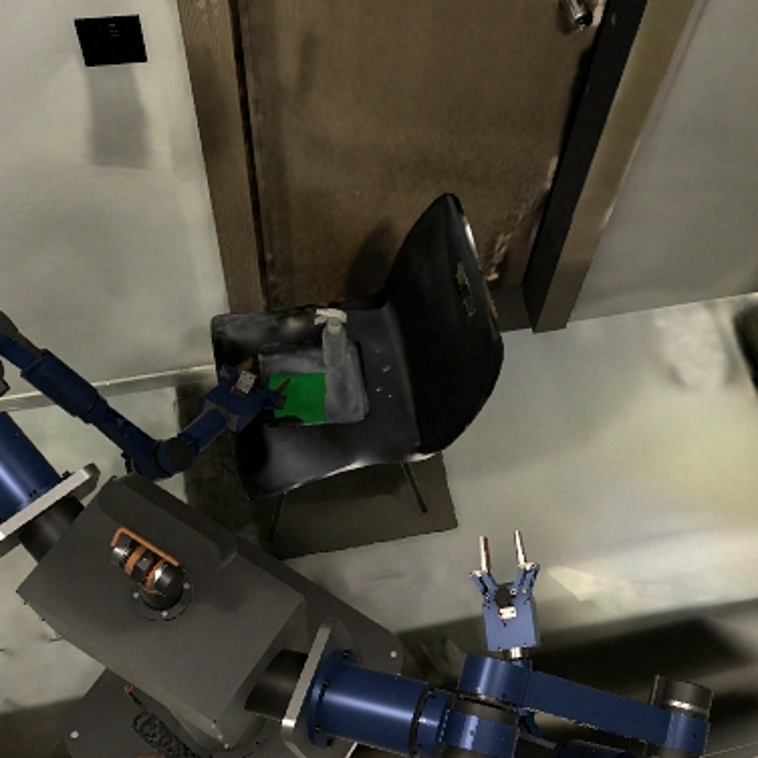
Please check if the black wall switch at [128, 37]'s width goes beyond 0.06 m. (yes/no)
=> yes
distance camera the black wall switch at [128, 37]
In m, please. Roughly is fine. Number only.
=> 1.7
Quick one: depth of the dark tray at [349, 398] (m)? Roughly is fine. Number only.
=> 2.3
